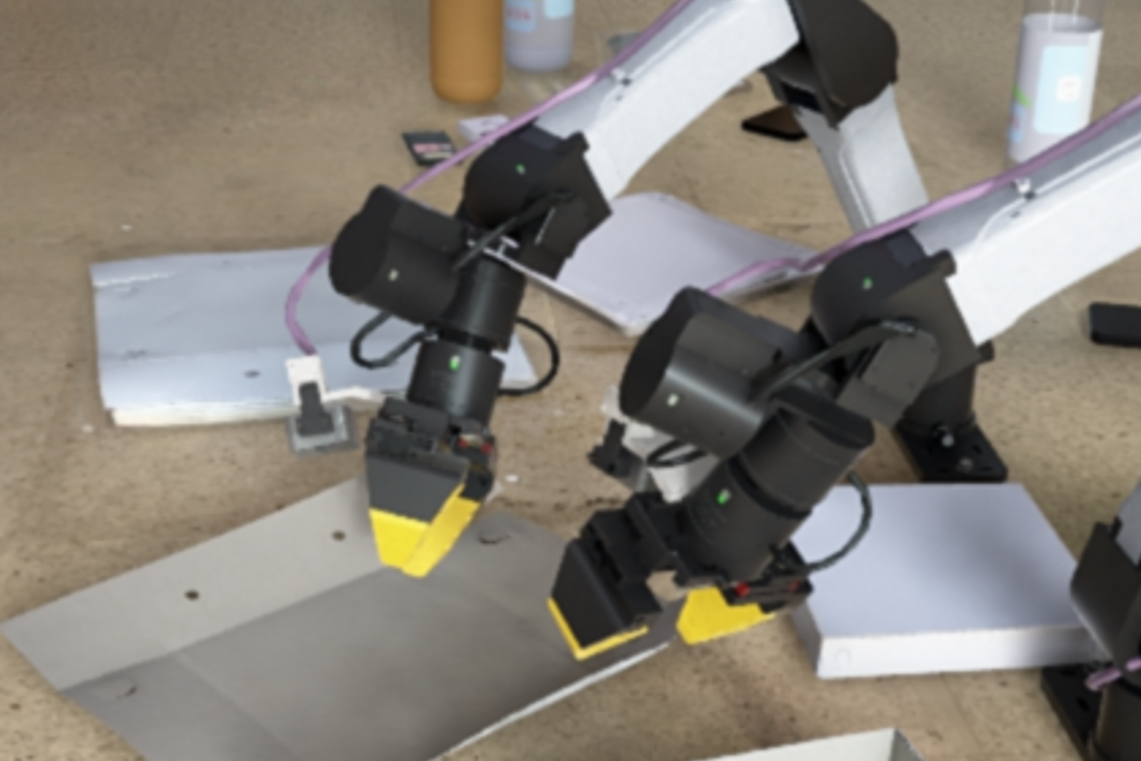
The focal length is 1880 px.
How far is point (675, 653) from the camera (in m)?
1.231
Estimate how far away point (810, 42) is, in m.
1.242
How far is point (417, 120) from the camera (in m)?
2.247
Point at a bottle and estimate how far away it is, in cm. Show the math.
Position in the image: (1052, 14)
Edge pixels: (1019, 30), (1099, 41)
Size in pixels = sqrt((1099 - 1019)**2 + (41 - 30)**2) = 81 px
True size ~ 8.6 cm
Distance = focal length * true size / size in pixels = 1880 * 8.6 / 81 = 199.6 cm
